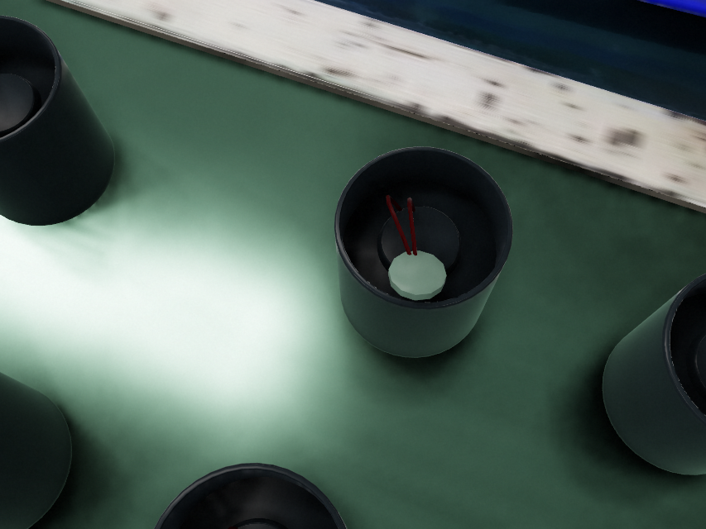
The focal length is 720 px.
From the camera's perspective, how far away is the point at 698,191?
0.328 metres

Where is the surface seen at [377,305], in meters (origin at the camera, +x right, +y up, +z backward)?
(0.009, -0.014, -0.253)

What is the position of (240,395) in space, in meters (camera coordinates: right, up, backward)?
(-0.047, -0.055, -0.302)

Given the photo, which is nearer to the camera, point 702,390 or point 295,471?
point 702,390

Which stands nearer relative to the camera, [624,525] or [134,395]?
[624,525]

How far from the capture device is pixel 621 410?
278mm

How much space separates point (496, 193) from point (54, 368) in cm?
19.7

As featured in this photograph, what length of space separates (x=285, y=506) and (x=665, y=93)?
0.263m

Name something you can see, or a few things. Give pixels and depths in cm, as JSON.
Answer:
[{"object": "black cylinder", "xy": [53, 152], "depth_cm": 29.0}]

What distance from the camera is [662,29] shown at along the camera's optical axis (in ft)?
1.195

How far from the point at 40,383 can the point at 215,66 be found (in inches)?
6.81

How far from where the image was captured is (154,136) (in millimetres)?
349

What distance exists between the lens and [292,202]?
0.335m

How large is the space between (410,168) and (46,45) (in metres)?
0.155

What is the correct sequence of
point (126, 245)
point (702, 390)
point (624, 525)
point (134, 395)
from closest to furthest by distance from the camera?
point (702, 390)
point (624, 525)
point (134, 395)
point (126, 245)

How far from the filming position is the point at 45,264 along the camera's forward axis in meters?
0.325

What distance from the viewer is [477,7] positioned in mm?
371

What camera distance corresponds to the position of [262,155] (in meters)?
0.344
